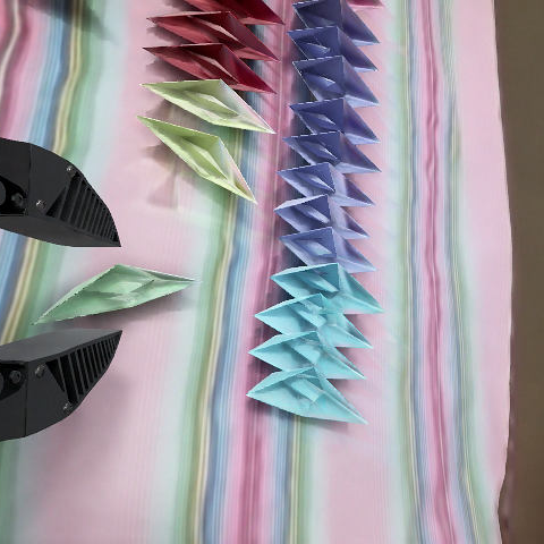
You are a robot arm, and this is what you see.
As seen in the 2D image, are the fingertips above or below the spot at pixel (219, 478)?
In the 2D image, the fingertips are above the spot at pixel (219, 478).

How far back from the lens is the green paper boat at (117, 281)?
Relative to the camera, the green paper boat at (117, 281) sits at a depth of 8.5 in.

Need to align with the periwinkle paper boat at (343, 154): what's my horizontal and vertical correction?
For a straight-on approach to the periwinkle paper boat at (343, 154), shift the end effector 4.9 in right and 4.1 in up.

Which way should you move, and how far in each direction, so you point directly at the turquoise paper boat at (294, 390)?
You point straight at the turquoise paper boat at (294, 390) after moving 3.4 in right and 2.7 in down.

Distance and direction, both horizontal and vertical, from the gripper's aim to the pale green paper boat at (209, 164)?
The lateral and vertical move bringing the gripper in line with the pale green paper boat at (209, 164) is 1.4 in right and 3.1 in up.

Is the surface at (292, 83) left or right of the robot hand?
Relative to my fingers, the surface at (292, 83) is on my right.

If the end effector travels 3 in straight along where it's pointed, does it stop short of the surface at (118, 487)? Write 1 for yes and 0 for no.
0

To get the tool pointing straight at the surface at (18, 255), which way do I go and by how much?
In the wrist camera view, aligning the jaws with the surface at (18, 255) takes a move of 2.1 in left and 0.7 in up.

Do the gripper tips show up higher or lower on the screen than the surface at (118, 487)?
In the shot, the gripper tips appear higher than the surface at (118, 487).

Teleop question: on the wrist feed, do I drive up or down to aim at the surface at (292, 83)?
For pointing at the surface at (292, 83), the required shift in the wrist image is up.

